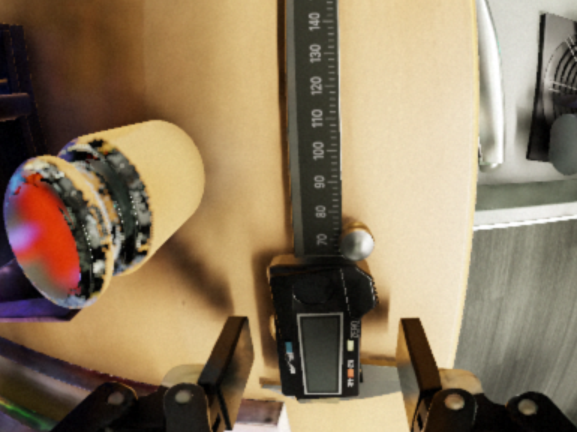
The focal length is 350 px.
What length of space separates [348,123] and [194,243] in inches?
2.80

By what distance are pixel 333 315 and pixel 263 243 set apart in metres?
0.035

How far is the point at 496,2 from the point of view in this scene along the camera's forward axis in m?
0.202

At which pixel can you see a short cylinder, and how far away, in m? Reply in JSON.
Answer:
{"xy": [132, 192], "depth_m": 0.076}

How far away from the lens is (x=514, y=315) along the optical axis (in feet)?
3.820

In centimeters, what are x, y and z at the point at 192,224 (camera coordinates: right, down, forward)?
(-3.5, 0.4, 12.8)

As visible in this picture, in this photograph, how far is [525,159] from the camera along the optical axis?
241 mm

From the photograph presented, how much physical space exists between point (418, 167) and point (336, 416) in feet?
0.411

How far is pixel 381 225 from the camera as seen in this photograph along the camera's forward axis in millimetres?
119

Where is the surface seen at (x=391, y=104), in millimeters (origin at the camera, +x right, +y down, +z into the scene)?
(32, -35, 104)

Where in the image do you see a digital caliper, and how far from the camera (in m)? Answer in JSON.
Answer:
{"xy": [304, 300], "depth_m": 0.118}

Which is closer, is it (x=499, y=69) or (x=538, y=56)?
(x=499, y=69)

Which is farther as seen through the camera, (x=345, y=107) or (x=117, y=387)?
(x=345, y=107)

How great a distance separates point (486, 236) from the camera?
1.068 m

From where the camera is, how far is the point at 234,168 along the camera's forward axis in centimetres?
11.9

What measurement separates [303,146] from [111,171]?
0.188 feet

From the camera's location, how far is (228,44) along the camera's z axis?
105 mm

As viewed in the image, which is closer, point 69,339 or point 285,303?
point 285,303

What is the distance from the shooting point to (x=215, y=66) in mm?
108
